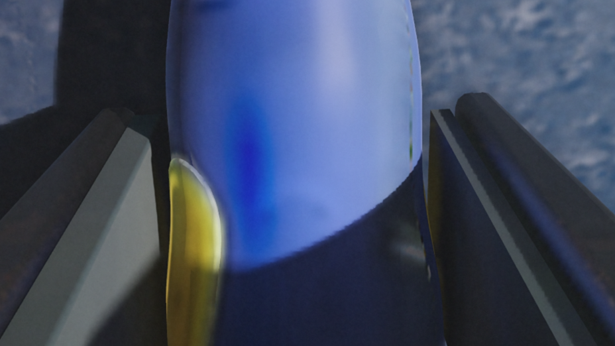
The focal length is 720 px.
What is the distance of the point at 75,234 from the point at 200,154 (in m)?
0.013

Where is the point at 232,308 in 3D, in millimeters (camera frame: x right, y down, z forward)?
(-6, 12, 62)

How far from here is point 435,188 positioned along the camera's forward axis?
73 mm

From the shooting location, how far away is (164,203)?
0.071m

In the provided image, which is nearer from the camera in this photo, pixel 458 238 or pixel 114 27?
pixel 458 238

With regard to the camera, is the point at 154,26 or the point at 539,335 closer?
the point at 539,335

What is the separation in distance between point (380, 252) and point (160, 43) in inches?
1.55

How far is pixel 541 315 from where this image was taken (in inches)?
1.62

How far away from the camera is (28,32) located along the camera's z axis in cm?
8.3

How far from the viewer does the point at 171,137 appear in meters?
0.064

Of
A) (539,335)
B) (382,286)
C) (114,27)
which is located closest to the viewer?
(539,335)

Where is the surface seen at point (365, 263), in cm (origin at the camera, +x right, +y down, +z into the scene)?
(0.5, 0.8, 6.1)

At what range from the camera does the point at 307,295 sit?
6.0 centimetres

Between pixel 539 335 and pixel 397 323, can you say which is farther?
pixel 397 323

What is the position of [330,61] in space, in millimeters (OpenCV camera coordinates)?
(2, -9, 55)

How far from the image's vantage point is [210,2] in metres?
0.056

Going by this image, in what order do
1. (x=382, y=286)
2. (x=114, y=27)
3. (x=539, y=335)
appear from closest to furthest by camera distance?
(x=539, y=335)
(x=382, y=286)
(x=114, y=27)

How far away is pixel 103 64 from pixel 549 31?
53mm

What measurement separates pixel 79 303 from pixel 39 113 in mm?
50

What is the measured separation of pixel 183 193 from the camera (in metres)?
0.062

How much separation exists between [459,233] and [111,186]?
0.030 m

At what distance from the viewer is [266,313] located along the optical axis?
0.199 ft
